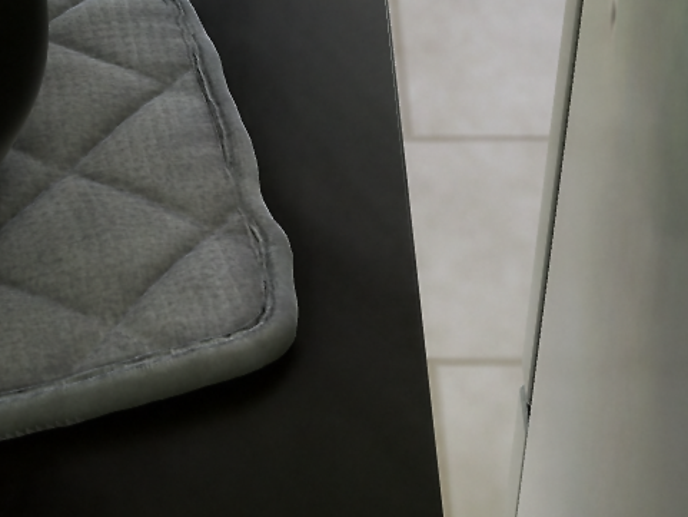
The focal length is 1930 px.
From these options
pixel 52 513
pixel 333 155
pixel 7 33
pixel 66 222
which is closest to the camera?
pixel 52 513

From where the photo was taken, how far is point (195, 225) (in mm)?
579

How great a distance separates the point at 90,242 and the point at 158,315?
0.123ft

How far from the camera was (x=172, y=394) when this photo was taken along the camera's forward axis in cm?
52.9

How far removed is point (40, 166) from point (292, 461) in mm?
140

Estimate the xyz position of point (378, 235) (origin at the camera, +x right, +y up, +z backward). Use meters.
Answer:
(0.010, 0.007, -0.590)

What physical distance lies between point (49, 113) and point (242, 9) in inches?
3.90

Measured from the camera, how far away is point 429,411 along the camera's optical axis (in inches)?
21.02

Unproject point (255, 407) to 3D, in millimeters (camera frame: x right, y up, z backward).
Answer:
(-24, -41, -533)

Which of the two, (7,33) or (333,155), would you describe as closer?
(7,33)

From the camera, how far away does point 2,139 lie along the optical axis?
21.92 inches

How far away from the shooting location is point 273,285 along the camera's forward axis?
0.557 metres

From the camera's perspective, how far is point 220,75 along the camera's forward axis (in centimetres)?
63.5

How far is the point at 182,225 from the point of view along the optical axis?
0.577 m

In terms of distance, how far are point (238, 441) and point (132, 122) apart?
0.136 meters

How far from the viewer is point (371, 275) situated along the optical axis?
22.67 inches

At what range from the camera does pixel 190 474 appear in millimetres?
513

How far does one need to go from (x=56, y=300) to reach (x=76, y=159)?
2.66 inches

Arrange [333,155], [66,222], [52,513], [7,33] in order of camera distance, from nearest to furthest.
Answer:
[52,513] → [7,33] → [66,222] → [333,155]

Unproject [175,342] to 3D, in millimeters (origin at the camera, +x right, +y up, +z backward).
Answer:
(-47, -24, -537)

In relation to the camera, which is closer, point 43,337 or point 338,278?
point 43,337

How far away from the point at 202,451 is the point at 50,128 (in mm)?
140

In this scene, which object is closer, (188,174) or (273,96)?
(188,174)
